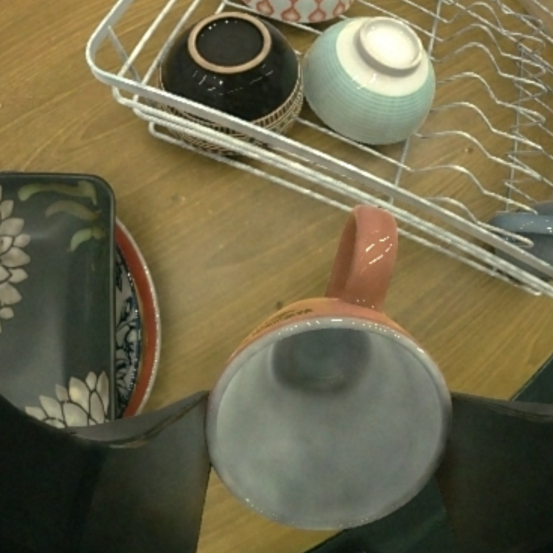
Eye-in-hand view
Please tell me the depth of the light green bowl located at (384, 58) as seen from the camera.
a) 14 cm
b) 23 cm
b)
Please tell me the depth of the spot at (481, 362) as seen from the camera.
a) 16 cm
b) 60 cm
c) 31 cm
c)
Please tell me the depth of the spot at (74, 247) as seen from the camera.
a) 22 cm
b) 10 cm
a)
Please tell me the depth of the orange-red mug located at (363, 397) as seen from the camera.
a) 16 cm
b) 9 cm
a)
